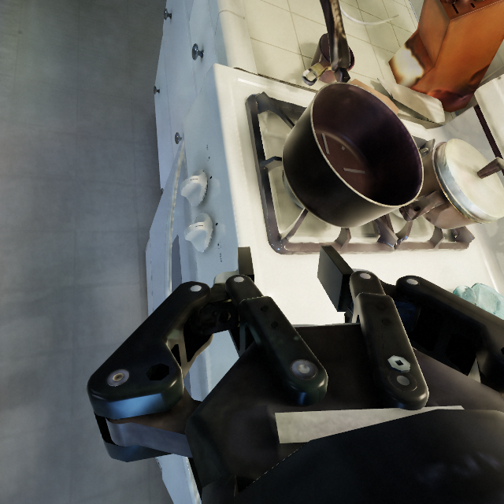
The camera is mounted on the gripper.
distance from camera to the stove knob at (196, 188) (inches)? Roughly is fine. about 17 in
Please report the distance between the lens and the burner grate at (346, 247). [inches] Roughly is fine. about 17 in
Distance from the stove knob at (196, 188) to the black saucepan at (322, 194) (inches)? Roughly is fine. about 7 in
